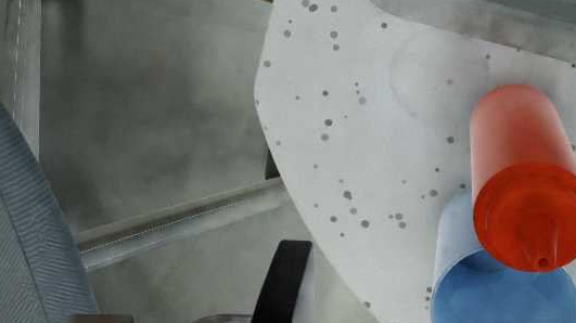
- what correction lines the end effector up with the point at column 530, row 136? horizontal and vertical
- 0.016 m to the right, then 0.003 m up
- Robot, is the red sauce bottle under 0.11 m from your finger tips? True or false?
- true
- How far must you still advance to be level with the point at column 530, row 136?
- 0.075 m
